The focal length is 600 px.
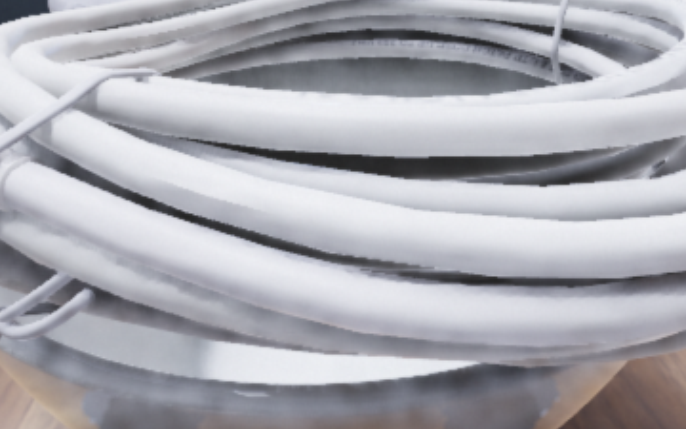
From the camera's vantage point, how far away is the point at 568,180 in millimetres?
72

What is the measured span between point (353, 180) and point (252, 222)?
0.033 ft

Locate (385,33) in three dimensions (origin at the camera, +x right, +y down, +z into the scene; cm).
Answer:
(1.2, -5.2, 16.3)

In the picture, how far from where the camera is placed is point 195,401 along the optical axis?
2.57 inches

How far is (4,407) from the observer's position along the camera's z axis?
19.8 centimetres

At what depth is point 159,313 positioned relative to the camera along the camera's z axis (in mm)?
65

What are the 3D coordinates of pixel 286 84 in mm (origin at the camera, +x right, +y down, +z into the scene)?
(-18, -41, 183)

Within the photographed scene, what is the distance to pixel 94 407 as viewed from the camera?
7.2 cm

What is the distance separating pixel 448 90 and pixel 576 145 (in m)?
0.12

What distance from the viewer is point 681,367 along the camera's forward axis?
20.6 centimetres

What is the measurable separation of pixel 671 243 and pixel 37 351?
0.07m

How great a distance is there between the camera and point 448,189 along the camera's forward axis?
55mm

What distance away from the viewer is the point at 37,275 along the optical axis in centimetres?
6.7

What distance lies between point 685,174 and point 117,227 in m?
0.05

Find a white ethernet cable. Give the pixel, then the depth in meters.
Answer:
(225, 203), 0.052 meters
